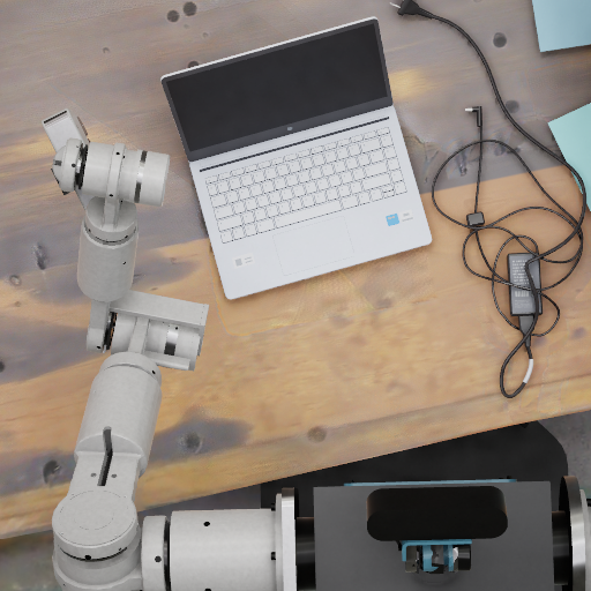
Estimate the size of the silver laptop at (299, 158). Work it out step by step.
Physical span ≈ 32.0 cm
Opposite edges: (196, 188), (401, 130)
Span in pixels = sqrt((401 - 196)^2 + (188 - 130)^2) = 213 px
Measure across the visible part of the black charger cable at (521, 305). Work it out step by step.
Physical span ≈ 6.4 cm
Opposite edges: (521, 290), (521, 333)
Span in pixels = 333 - 290 = 43 px
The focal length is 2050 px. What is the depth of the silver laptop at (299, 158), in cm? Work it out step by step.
Distance = focal length * physical span / span in pixels = 2050 * 32.0 / 213 = 308.0 cm
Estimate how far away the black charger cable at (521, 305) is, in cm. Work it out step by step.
Distance = focal length * physical span / span in pixels = 2050 * 6.4 / 43 = 305.1 cm
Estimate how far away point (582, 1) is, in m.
3.077
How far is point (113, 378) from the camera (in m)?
2.630
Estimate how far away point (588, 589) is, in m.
2.457
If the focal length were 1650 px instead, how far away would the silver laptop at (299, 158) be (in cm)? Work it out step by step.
Distance = focal length * physical span / span in pixels = 1650 * 32.0 / 213 = 247.9 cm
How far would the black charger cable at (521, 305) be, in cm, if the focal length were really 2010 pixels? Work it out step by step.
Distance = focal length * physical span / span in pixels = 2010 * 6.4 / 43 = 299.2 cm
